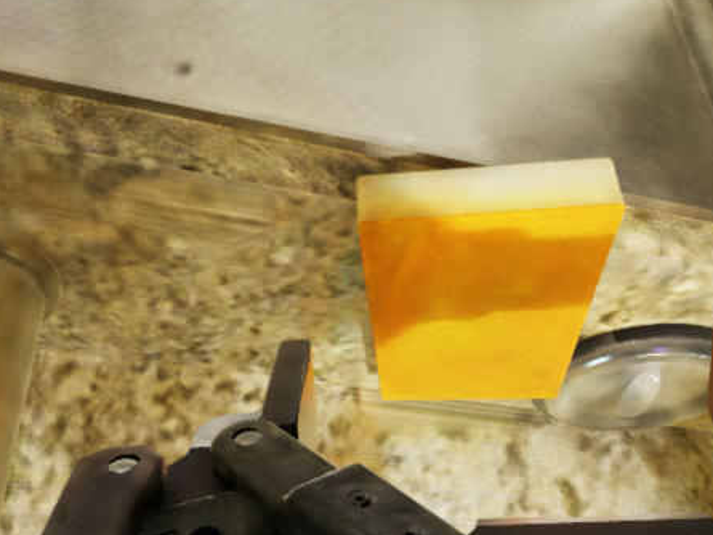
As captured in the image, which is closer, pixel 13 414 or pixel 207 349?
pixel 13 414

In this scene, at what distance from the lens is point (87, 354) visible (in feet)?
0.981

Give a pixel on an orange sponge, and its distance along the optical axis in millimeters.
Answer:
(454,249), 213 millimeters

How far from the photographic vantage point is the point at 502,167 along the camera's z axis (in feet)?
0.689

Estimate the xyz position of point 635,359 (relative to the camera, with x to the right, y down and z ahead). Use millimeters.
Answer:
(102, 34, 285)

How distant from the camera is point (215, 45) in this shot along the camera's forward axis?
0.234 m

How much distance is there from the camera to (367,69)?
0.249 metres

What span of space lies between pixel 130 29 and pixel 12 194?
0.196 ft

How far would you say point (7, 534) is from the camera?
0.256 meters

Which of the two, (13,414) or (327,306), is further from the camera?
(327,306)

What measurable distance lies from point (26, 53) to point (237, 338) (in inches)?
5.00

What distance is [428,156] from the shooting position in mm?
236

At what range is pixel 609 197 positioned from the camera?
0.201m

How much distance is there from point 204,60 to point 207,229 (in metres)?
0.051

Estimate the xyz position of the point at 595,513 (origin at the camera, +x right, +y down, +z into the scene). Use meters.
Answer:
(0.101, 0.105, 0.330)

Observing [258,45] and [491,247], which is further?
[258,45]

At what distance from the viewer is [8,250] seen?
0.230 metres

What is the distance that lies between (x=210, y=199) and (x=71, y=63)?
0.176 feet
